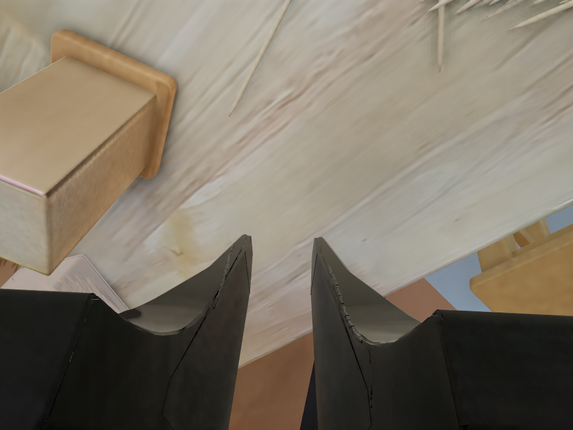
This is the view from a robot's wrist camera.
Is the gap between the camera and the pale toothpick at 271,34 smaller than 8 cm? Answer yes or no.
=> No.
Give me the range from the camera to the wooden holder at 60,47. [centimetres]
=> 20 cm.
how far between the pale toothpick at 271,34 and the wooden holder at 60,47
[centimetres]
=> Close to 9 cm.
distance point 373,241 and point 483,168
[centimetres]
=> Estimated: 6 cm.
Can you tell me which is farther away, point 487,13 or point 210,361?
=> That would be point 487,13.
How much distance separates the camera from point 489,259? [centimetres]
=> Somewhere near 66 cm.
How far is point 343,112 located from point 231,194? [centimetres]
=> Roughly 7 cm.
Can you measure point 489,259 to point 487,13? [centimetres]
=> The distance is about 56 cm.
